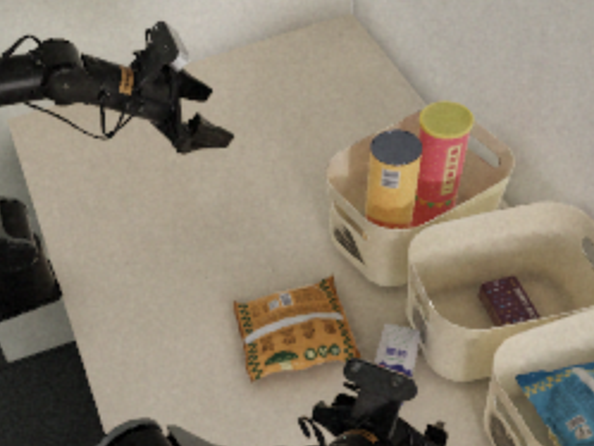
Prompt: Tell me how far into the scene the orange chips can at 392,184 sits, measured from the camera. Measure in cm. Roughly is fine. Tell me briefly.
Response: 123cm.

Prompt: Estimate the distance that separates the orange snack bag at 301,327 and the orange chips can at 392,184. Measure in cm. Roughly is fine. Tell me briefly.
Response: About 23cm.

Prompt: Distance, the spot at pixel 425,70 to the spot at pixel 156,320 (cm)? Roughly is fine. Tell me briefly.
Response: Approximately 64cm.

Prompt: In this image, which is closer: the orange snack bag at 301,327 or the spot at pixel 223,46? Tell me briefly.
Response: The orange snack bag at 301,327.

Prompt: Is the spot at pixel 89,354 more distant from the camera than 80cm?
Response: yes

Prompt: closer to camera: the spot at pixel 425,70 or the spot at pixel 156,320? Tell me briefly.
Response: That would be the spot at pixel 156,320.

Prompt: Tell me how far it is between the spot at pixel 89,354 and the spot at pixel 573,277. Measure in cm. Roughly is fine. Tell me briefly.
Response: It comes to 68cm.

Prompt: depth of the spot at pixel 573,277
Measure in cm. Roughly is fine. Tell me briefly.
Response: I'd say 128cm.

